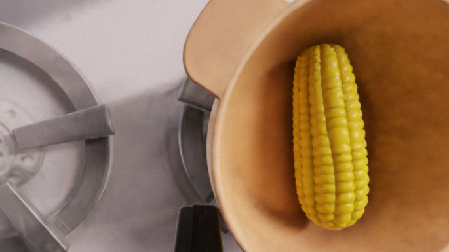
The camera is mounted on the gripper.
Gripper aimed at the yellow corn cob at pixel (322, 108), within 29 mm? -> no
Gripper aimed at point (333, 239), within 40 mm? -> no
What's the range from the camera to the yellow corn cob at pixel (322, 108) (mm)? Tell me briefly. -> Looks like 115 mm.
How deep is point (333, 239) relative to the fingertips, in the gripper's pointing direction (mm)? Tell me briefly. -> 50 mm forward.
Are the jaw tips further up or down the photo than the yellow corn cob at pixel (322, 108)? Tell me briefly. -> The jaw tips are further down in the photo.
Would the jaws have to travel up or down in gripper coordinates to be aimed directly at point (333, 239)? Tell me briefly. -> It's down.
